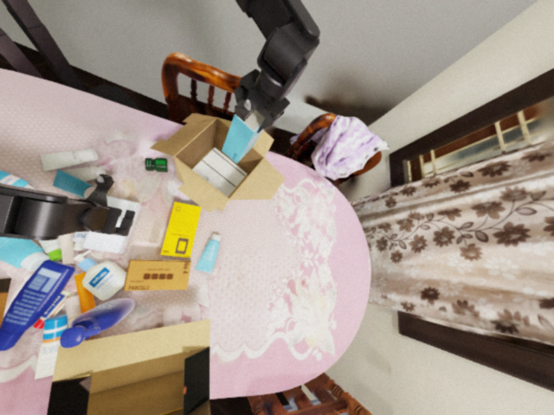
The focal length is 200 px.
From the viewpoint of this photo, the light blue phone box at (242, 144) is 20.8 inches away.
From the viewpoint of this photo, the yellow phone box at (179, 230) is 25.3 inches away.
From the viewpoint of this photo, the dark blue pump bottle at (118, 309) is 18.9 inches away.
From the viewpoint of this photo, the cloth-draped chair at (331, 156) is 33.1 inches away.
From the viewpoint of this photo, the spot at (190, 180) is 21.6 inches away.
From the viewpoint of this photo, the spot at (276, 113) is 16.4 inches away.
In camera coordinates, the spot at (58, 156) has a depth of 23.5 inches.
